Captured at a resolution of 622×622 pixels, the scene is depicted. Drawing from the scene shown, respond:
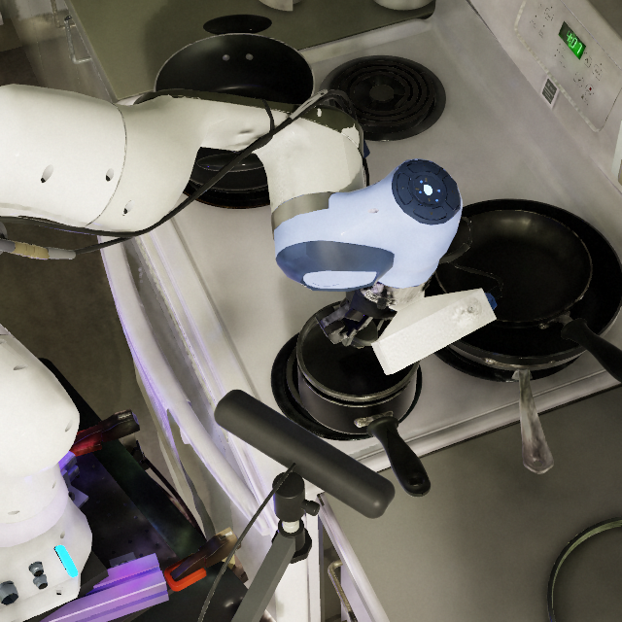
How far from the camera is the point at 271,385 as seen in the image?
5.492ft

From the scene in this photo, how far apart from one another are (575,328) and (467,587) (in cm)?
35.3

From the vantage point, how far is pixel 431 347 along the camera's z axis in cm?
138.1

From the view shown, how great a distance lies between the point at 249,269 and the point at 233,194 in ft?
0.61

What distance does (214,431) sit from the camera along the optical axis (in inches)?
70.34

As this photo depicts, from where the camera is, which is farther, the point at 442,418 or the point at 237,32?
the point at 237,32

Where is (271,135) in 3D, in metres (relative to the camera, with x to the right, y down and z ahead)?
(-0.037, -0.165, 1.260)

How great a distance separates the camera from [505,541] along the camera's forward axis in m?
1.52

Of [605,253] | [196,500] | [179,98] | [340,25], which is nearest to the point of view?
[179,98]

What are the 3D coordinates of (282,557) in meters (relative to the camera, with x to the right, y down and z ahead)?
(-0.025, 0.216, 1.173)

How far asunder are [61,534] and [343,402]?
37.0 cm

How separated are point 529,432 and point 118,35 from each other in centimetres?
100.2

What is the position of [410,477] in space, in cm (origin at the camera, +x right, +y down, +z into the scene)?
(10.8, 18.1, 145.2)

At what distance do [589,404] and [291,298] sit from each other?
1.347 feet

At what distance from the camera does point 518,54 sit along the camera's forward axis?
1.85m

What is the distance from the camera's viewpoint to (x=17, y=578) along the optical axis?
1.55 metres

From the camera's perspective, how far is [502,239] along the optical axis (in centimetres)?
179.7

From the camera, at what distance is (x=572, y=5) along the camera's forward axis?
172.6cm

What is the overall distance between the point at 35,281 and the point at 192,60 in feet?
3.94

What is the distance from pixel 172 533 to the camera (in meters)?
1.73

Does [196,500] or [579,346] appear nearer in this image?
[579,346]

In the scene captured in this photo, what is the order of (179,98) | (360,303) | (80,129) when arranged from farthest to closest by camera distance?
(360,303), (179,98), (80,129)

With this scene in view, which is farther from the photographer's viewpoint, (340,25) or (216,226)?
(340,25)
